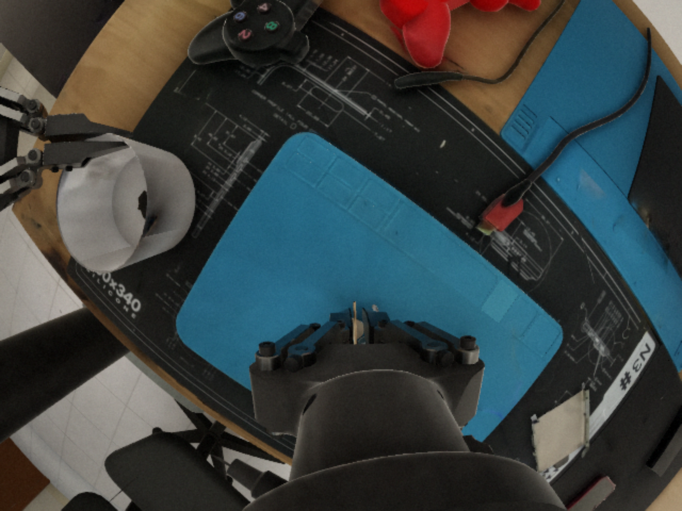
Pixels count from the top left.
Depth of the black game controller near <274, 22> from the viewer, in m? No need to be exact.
~0.17 m
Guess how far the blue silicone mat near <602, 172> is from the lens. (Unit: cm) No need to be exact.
~23 cm
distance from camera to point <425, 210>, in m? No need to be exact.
~0.23 m
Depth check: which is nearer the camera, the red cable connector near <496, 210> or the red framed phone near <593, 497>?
the red cable connector
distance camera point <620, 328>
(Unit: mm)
~246 mm
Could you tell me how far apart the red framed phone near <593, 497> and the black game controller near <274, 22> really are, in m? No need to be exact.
~0.66 m
